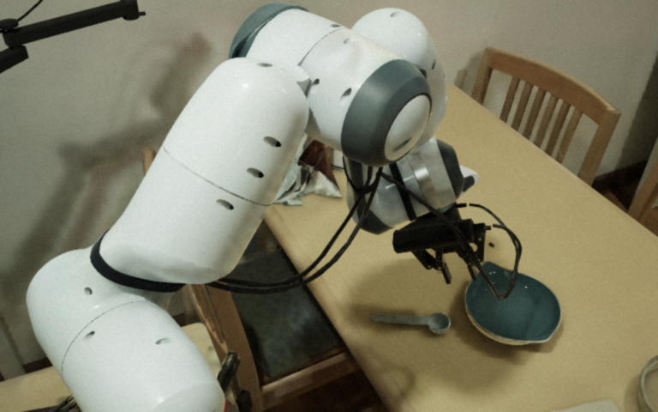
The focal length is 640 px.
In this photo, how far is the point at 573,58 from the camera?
2251 mm

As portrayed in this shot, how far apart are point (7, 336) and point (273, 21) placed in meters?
1.50

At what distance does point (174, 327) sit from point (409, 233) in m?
0.56

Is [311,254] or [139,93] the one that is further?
[139,93]

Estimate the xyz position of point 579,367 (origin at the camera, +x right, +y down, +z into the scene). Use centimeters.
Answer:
(45.0, 29.0, 114.7)

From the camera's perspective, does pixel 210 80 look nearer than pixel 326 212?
Yes

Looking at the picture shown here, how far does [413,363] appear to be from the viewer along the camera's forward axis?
3.768ft

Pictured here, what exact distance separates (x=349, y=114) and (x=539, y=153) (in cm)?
124.2

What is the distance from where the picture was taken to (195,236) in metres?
0.53

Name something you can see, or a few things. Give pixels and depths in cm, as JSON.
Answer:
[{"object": "light blue spoon", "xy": [440, 319], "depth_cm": 121.9}]

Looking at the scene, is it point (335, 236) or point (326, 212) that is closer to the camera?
point (335, 236)

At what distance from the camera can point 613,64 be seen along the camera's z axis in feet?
7.77

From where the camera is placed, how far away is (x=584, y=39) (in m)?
2.22

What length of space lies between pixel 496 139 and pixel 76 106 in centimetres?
108.4

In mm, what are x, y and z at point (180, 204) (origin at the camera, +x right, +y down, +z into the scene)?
(-123, -1, 527)

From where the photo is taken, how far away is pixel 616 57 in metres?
2.35

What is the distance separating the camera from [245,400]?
1056 millimetres

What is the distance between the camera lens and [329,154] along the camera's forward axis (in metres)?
1.56
